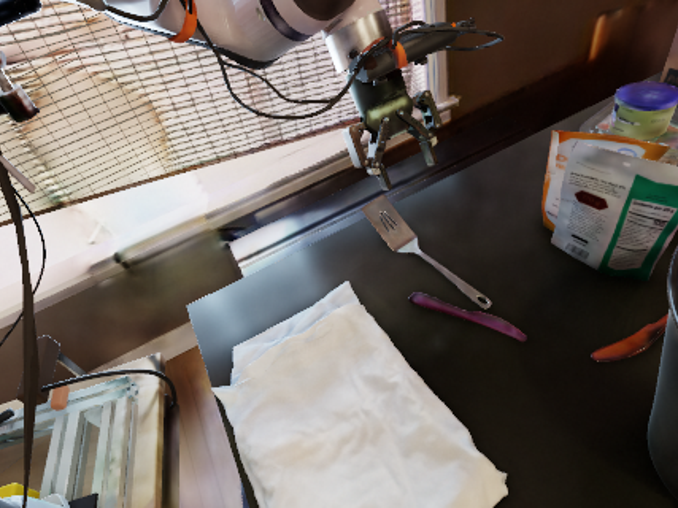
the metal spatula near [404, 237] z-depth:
0.806 m.
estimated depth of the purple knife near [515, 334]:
0.645 m.
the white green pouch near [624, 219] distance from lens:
0.603 m.
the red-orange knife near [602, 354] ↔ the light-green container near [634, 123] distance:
0.414 m.
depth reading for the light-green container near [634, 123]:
0.764 m.
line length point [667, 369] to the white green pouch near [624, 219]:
0.269 m.
